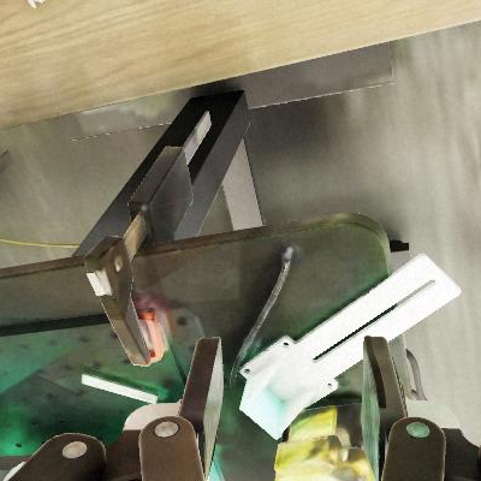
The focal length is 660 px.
<question>Which gripper-frame move puts the fingers right at the white bracket located at <278, 389>?
A) left: 0.010 m / up: 0.198 m / forward: 0.261 m B) left: 0.010 m / down: 0.198 m / forward: 0.261 m</question>
<answer>B)</answer>
<question>What translation of the gripper, in its own frame, lands the fingertips on the loose cable tie located at <232, 374>?
A) left: 0.045 m / up: 0.188 m / forward: 0.264 m B) right: 0.045 m / down: 0.188 m / forward: 0.264 m C) right: 0.045 m / up: 0.188 m / forward: 0.264 m D) left: 0.045 m / down: 0.188 m / forward: 0.264 m</question>
<answer>D)</answer>
<question>Determine whether the surface at <177, 173> is positioned to the right of the gripper in the frame.
A) Yes B) No</question>
<answer>B)</answer>
<question>What move do the gripper fingers need, in their own frame, to reach the surface at <131, 403>?
A) right: 0.128 m / up: 0.221 m / forward: 0.273 m B) right: 0.128 m / down: 0.221 m / forward: 0.273 m C) left: 0.128 m / up: 0.221 m / forward: 0.273 m D) left: 0.128 m / down: 0.221 m / forward: 0.273 m</question>
<answer>D)</answer>
<question>how much further does the gripper need to advance to be level with the surface at <306, 238>
A) 0.497 m B) 0.248 m</question>
<answer>B)</answer>
<question>Give the lateral move that would center the gripper on the surface at <306, 238>.</question>
<answer>Right: 0.010 m</answer>
<question>What depth would a depth sensor at the camera report for the surface at <177, 173>?
A) 0.554 m B) 0.921 m</question>
<answer>A)</answer>
